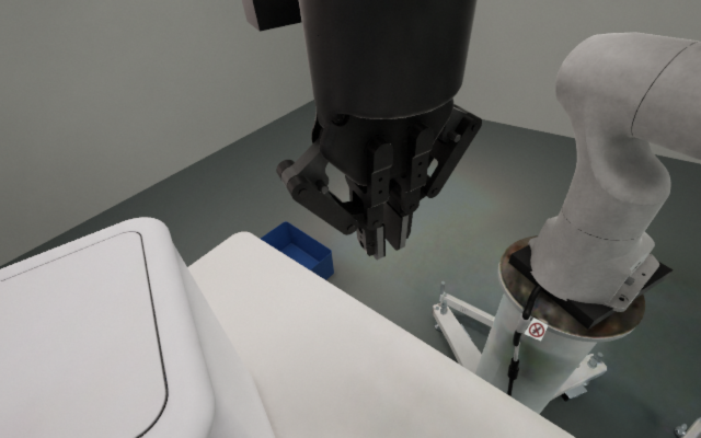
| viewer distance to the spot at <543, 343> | 62.9 cm |
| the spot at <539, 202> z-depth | 187.4 cm |
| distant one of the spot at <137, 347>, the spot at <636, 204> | the spot at <636, 204> |
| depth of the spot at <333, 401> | 49.3 cm |
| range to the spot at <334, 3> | 11.6 cm |
